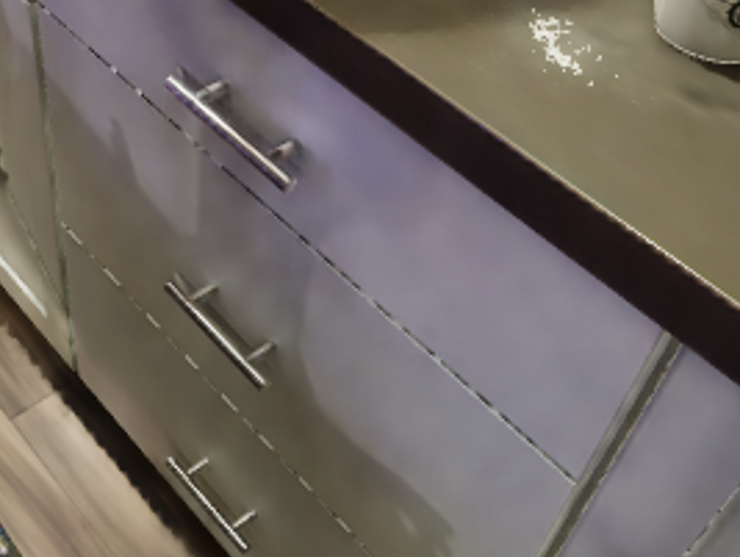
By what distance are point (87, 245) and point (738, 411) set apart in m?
0.732

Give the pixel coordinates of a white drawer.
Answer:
[151,386]

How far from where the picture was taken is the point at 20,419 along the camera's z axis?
4.721 feet

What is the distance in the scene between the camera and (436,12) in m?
0.606

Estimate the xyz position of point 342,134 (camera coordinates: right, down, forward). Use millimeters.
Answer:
(-18, -91, 657)

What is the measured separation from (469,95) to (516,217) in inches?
2.71

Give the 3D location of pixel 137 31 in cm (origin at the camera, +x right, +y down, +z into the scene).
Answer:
(-18.0, -19.1, 78.3)

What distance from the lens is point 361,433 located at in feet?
2.747

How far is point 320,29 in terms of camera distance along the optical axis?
1.983 feet

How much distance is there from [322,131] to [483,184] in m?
0.140

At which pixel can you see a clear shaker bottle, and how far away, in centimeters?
(730, 4), 57.3 centimeters

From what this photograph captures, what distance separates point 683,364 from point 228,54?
35.2 centimetres

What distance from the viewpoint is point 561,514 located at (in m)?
0.698

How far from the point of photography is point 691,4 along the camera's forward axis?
58.5 cm

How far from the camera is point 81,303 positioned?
1196 millimetres

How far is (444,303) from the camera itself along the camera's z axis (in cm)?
66.9
